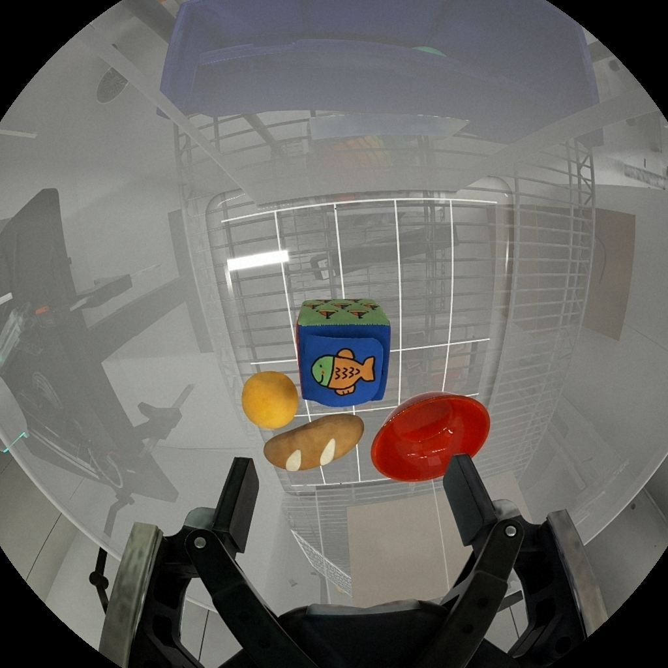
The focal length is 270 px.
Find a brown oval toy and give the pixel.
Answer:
(314, 446)

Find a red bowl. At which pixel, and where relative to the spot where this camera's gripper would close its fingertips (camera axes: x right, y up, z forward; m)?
[406, 442], offset (0.098, -0.103, 0.249)

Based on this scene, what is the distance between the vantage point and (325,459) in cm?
31.2

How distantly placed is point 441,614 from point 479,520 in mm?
38

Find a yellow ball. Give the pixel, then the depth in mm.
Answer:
(279, 393), 277 mm

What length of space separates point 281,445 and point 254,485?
0.766ft

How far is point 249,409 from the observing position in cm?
27.5

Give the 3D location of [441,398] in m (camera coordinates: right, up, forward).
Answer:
(0.117, -0.070, 0.274)

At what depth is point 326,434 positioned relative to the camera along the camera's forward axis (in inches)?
12.07

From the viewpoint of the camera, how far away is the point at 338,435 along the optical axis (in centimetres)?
30.7

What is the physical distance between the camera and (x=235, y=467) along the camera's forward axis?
96mm

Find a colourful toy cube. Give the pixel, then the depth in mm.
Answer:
(355, 333), 216 mm

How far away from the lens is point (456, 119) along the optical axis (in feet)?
0.264

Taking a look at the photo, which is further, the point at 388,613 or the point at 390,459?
the point at 390,459

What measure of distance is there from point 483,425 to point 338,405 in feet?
0.699

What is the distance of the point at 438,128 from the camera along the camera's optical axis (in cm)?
9.3

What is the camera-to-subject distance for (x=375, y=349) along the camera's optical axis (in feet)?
0.703

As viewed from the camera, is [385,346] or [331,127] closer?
[331,127]

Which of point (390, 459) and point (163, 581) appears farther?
point (390, 459)

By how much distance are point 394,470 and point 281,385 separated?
203 millimetres

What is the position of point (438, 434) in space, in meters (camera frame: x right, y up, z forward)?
(0.155, -0.149, 0.365)
